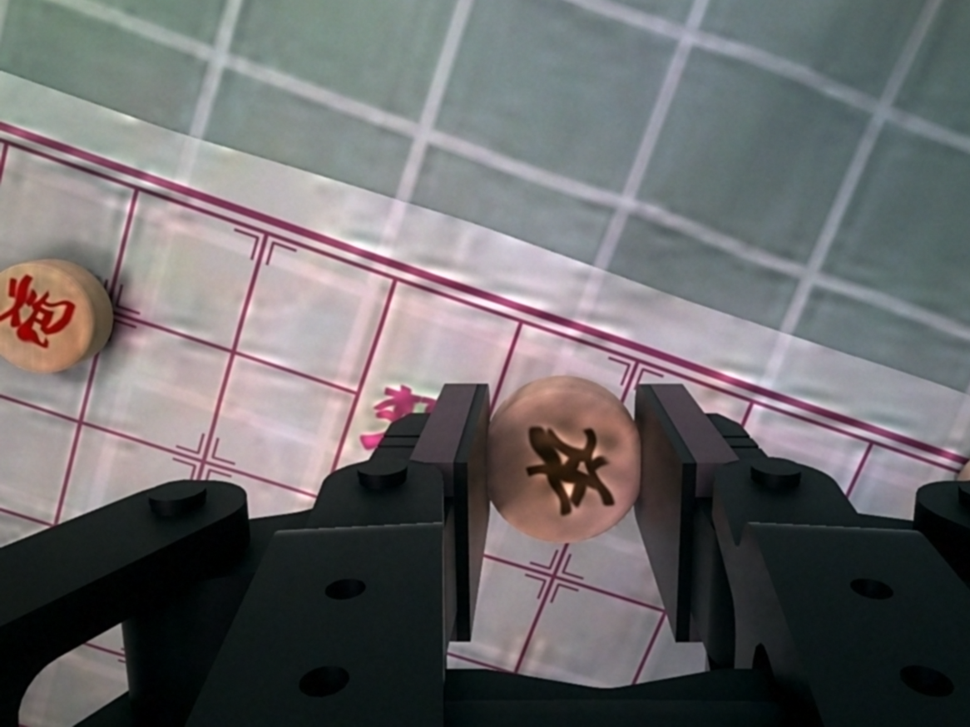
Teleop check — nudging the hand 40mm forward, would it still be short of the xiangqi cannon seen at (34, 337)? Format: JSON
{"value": true}
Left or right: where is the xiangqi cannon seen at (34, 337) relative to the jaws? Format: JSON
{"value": "left"}
